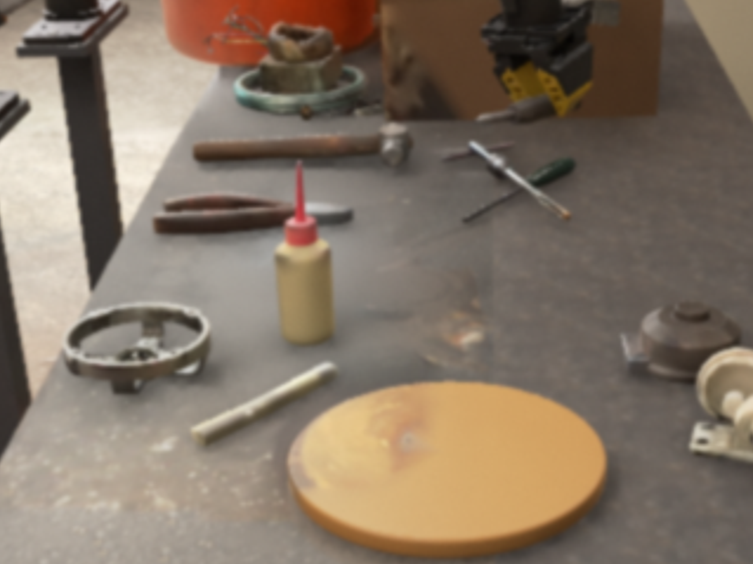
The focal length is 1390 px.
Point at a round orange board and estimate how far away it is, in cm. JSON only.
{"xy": [473, 492], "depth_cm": 83.5}
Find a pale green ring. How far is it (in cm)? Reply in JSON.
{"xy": [343, 93], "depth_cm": 160.9}
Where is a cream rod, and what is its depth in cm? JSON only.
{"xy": [220, 423], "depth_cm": 93.3}
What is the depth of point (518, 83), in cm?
134.7
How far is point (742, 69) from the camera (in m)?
2.795
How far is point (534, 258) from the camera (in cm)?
118.8
